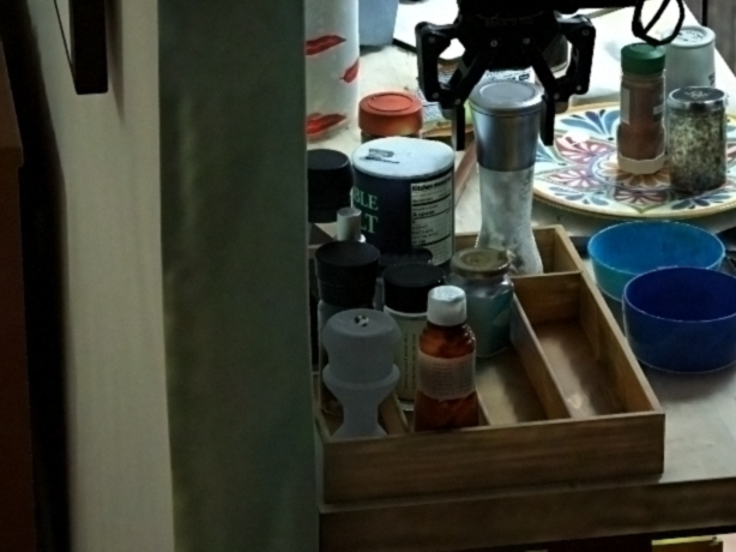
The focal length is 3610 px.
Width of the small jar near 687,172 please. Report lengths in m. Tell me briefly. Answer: 0.05 meters
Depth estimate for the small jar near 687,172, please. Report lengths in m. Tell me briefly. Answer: About 3.24 meters.
